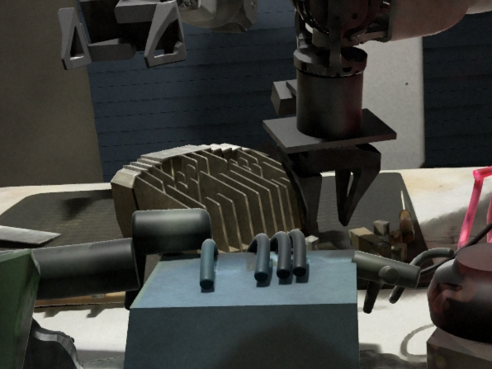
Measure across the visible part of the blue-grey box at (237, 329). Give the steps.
True span: about 14.5 cm
Opposite edges: (127, 331), (358, 328)
Span in the image = sqrt((358 - 127)^2 + (331 - 328)^2) = 231 px
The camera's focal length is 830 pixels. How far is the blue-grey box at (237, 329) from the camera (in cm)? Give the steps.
Distance = focal length * true span / span in the image = 830 * 14.5 / 231 = 52.1 cm
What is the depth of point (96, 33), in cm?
96.6
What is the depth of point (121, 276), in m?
0.589
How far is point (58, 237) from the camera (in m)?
0.950
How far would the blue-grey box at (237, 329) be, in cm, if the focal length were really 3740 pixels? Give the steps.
Distance = focal length * true span / span in the image = 3740 * 14.5 / 231 = 234.8 cm
